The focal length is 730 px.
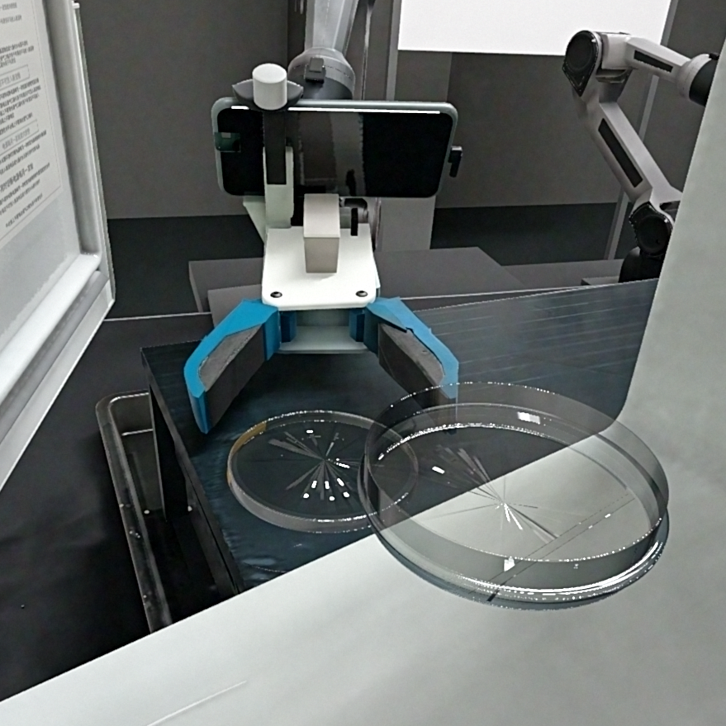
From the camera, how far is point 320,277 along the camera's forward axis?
0.450m

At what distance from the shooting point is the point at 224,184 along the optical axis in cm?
48.3

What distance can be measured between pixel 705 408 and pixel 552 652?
115 mm

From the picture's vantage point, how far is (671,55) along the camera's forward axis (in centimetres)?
99.5

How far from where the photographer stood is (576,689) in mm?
177

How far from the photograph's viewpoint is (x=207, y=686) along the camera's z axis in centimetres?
17.4

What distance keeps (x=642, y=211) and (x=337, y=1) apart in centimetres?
59.3

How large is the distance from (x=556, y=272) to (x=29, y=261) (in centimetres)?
99.5

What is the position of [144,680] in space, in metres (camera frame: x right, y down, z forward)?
(-0.053, 0.076, 0.175)

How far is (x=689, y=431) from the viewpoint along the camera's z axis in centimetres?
26.4

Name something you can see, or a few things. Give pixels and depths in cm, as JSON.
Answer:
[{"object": "petri dish", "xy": [575, 477], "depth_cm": 25.2}]

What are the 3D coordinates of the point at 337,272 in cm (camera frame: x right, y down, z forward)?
(-1.6, -5.6, 45.6)

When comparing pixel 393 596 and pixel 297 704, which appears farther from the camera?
pixel 393 596

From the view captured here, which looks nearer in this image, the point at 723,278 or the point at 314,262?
the point at 723,278

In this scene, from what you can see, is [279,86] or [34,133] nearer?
[34,133]

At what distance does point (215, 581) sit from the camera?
0.500 metres

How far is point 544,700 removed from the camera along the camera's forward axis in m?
0.174

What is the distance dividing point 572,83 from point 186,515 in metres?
0.872
